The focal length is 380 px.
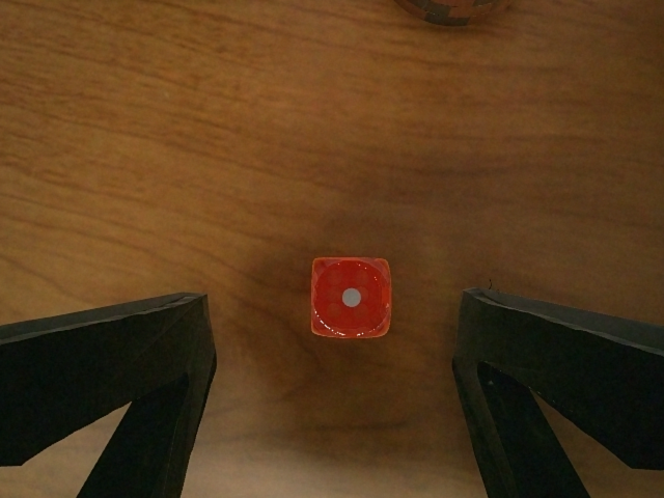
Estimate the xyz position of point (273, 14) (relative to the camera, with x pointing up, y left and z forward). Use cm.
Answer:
(5.9, 1.5, 9.6)

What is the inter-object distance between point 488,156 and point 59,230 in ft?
0.343

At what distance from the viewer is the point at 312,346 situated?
90 millimetres

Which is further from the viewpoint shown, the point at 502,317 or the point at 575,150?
the point at 575,150

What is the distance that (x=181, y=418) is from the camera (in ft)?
0.202

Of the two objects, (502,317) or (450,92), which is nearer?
(502,317)

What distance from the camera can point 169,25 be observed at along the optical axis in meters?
0.096

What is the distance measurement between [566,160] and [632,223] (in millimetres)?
22

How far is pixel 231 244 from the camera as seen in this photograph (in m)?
0.091

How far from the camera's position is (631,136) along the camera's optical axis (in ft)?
0.308

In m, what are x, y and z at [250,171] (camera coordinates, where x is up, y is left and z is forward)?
(0.019, 0.020, 0.093)

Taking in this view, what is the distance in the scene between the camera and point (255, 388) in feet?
0.292

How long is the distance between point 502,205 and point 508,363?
0.050 meters

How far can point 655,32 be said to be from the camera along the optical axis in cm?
9.6

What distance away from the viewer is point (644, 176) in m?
0.093

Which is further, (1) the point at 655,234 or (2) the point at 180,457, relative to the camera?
(1) the point at 655,234

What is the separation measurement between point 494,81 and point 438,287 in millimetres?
53
